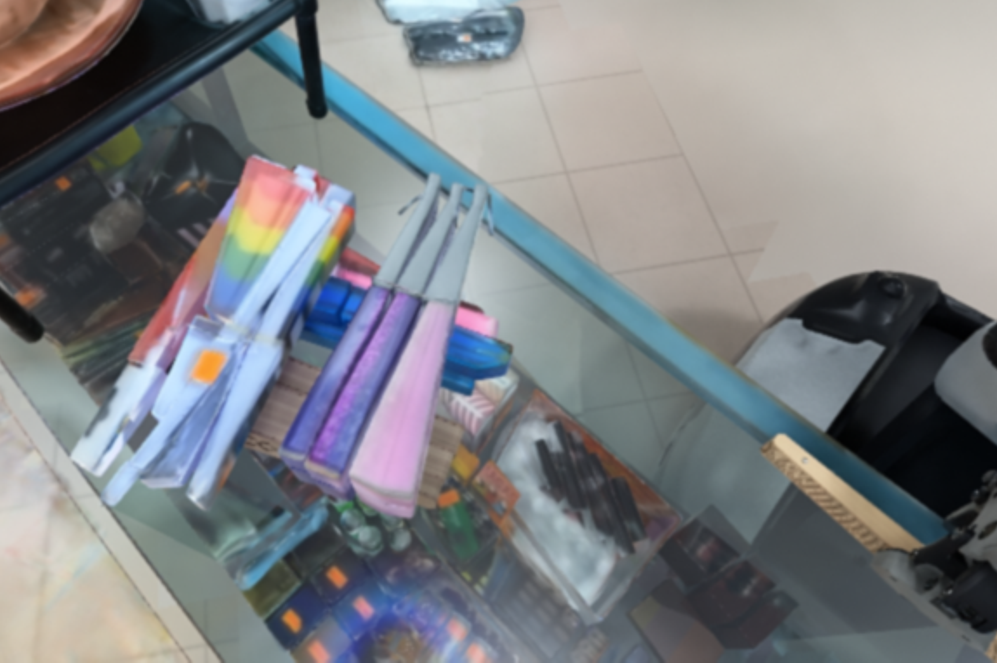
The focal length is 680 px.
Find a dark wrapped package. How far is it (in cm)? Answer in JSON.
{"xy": [450, 44], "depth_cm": 192.7}
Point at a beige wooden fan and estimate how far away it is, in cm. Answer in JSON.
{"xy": [798, 471], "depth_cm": 43.8}
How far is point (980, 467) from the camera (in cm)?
95.0
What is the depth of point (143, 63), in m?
0.486
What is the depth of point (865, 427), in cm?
118.9
